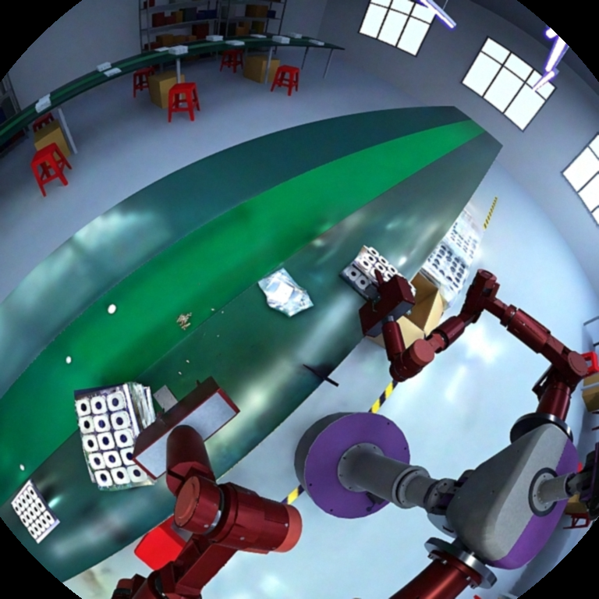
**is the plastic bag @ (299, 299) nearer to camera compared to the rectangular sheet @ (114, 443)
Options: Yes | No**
No

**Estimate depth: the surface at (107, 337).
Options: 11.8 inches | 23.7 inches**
23.7 inches

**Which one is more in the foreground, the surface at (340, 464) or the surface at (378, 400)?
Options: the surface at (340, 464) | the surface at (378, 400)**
the surface at (340, 464)

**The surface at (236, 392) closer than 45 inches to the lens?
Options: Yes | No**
Yes

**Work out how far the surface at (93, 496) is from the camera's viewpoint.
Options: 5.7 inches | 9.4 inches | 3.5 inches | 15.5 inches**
15.5 inches

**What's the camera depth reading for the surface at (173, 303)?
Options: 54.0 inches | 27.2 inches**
27.2 inches

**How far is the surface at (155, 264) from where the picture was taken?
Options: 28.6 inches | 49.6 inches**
28.6 inches

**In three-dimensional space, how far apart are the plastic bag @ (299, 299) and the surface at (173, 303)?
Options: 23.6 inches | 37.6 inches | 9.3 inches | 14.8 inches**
14.8 inches

